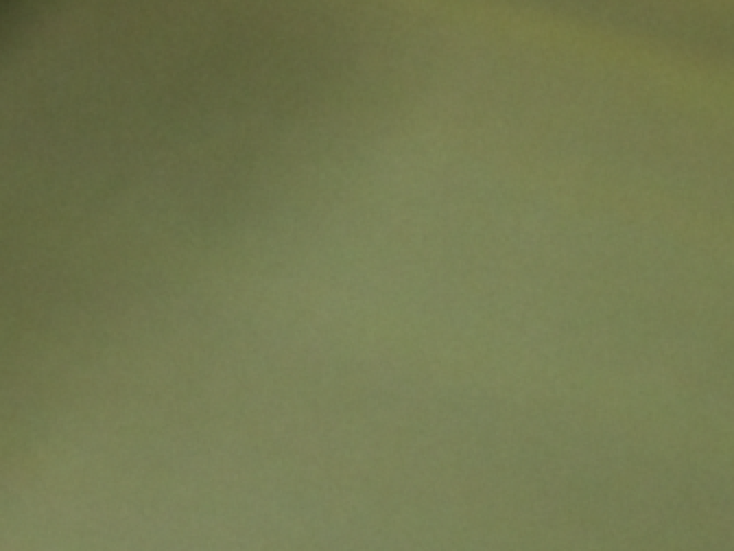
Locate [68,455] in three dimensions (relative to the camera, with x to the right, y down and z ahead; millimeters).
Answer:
(-26, 16, 162)

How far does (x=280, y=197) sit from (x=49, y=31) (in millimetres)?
36

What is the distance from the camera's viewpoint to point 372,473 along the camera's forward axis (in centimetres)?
15.9

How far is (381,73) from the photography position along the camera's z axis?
190 millimetres

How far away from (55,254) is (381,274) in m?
0.031

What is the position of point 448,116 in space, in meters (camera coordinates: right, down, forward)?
(0.008, -0.016, 0.186)

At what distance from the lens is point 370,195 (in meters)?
0.180

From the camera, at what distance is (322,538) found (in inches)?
6.12

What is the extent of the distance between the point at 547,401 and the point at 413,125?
36 mm

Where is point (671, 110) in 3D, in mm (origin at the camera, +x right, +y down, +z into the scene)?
(31, -17, 185)

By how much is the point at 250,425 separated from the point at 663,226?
45mm

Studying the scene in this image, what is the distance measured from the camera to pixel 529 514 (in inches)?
6.14

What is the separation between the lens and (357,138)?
7.27 inches

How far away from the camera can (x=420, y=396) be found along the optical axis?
0.164 m

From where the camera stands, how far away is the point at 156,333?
17.0 cm

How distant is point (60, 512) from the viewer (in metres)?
0.158
